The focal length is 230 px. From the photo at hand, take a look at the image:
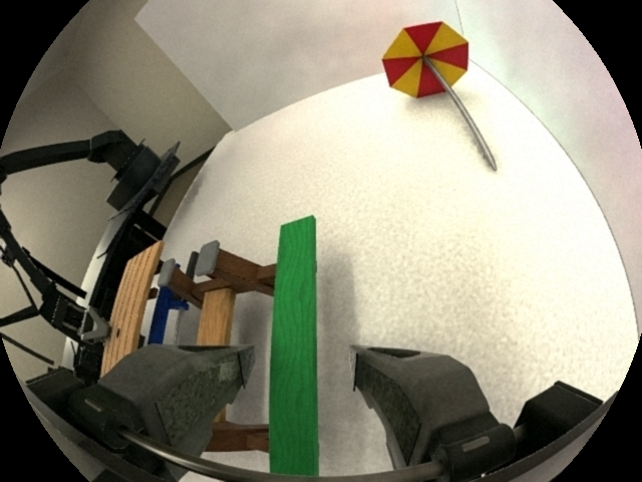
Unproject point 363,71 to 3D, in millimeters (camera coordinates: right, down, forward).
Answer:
(93, -370, 403)

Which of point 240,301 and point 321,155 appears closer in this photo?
point 240,301

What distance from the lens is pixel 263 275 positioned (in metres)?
0.163

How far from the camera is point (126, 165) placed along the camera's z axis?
1.079 ft

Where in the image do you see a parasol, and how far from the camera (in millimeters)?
(415, 58), 232 millimeters

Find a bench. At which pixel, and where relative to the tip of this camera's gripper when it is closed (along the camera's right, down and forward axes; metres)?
(298, 426), offset (0.000, 0.029, -0.027)

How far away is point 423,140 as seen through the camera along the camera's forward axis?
0.238 meters

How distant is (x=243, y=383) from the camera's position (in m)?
0.096

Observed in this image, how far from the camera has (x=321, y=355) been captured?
165mm

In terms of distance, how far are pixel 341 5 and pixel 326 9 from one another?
0.030 meters

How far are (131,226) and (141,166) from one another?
25.3 centimetres

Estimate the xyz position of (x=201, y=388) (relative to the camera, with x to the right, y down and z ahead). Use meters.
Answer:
(-0.044, 0.054, 0.064)

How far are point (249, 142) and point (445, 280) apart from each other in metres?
0.480

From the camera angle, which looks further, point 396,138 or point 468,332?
point 396,138

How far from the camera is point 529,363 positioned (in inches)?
3.64

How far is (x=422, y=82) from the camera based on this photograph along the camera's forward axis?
266 mm

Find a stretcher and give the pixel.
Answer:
(214, 307)

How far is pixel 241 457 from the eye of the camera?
0.441 feet

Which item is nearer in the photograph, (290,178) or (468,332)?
(468,332)

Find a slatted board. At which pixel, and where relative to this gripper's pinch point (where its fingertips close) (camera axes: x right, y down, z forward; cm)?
(138, 267), offset (-18.1, -3.8, 7.2)

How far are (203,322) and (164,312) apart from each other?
2.53 inches

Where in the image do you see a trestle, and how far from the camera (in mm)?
(245, 271), 160 mm
